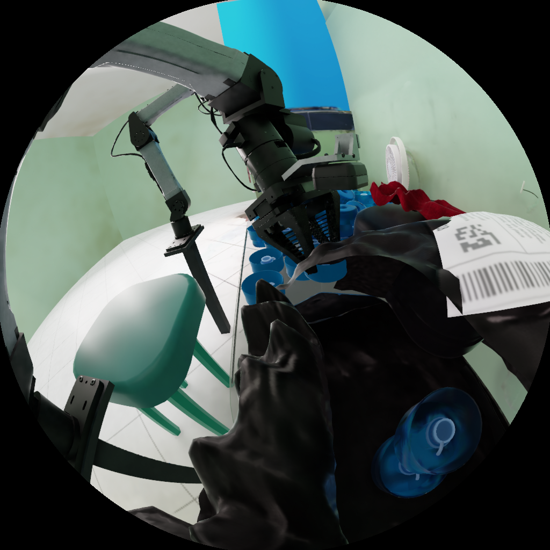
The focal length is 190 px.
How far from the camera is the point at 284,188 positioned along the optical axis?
17.2 cm

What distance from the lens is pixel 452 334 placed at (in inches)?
4.08

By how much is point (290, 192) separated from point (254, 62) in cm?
17.6

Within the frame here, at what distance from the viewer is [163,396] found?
0.209 m

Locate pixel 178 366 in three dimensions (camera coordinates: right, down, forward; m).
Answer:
(-0.145, 0.137, 0.239)

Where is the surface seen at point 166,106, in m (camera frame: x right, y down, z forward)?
(-0.323, -0.502, 0.347)

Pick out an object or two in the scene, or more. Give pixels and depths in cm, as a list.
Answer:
- white fan (400, 168): 38.3 cm
- green plastic stool (146, 339): 25.0 cm
- red cloth (422, 204): 19.8 cm
- blue cap (429, 426): 6.0 cm

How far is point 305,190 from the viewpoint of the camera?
0.181 meters

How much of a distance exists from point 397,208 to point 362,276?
0.155m

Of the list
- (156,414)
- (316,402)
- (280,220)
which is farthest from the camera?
(156,414)

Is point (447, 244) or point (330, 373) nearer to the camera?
point (447, 244)

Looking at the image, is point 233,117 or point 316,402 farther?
point 233,117

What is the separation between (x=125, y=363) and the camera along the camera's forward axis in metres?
0.211

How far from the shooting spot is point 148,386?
0.631ft

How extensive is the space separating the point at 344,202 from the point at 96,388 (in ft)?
1.808

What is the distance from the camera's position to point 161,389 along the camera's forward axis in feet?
0.682

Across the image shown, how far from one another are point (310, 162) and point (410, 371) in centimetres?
20.6

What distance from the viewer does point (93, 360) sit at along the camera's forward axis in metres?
0.211
